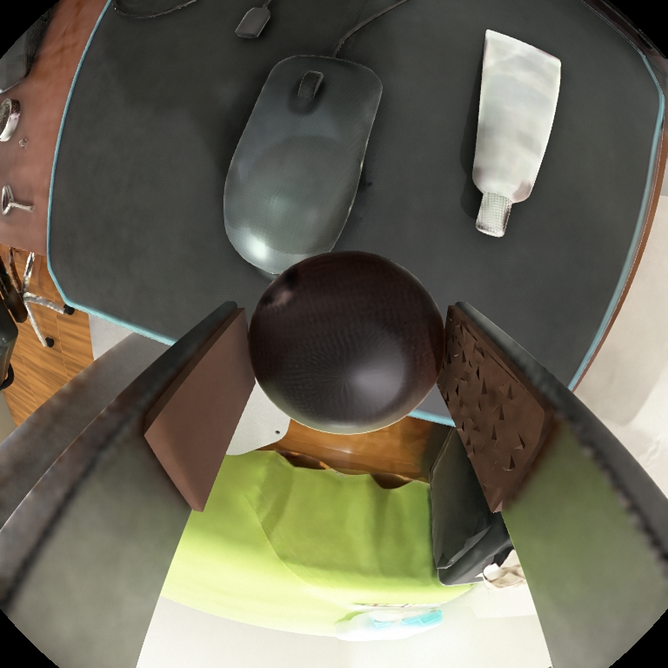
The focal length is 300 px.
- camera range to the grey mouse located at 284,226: 12.3 centimetres.
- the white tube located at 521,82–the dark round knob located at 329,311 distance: 16.2 centimetres.
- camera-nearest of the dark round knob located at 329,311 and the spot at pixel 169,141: The dark round knob located at 329,311.
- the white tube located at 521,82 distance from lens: 9.3 centimetres.
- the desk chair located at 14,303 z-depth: 60.8 centimetres.
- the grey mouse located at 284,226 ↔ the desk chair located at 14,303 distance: 120.7 centimetres.
